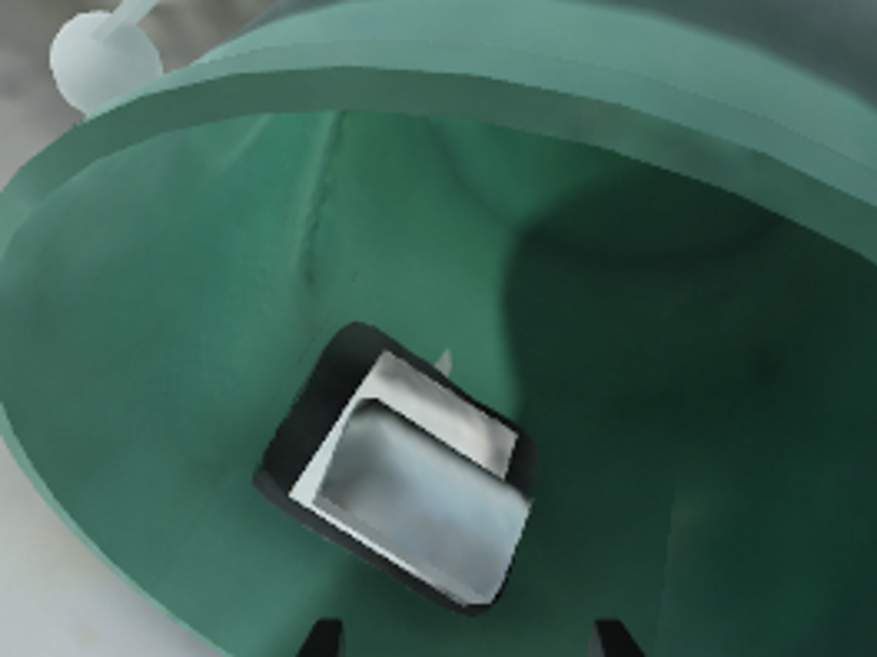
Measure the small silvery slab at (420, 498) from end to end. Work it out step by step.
Actual span: about 4.9 cm
Opposite edges: (335, 445), (511, 555)
Apparent span = sqrt((511 - 335)^2 + (555 - 445)^2) = 208 px
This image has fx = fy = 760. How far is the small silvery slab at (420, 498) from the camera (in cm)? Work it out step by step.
Distance from the camera = focal length * actual span / apparent span = 760 * 4.9 / 208 = 17.9 cm
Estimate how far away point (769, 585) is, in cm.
18.4
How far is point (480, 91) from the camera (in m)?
0.063
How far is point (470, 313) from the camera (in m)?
0.279
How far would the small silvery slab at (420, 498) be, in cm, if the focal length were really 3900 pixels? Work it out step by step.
Distance from the camera = focal length * actual span / apparent span = 3900 * 4.9 / 208 = 91.9 cm
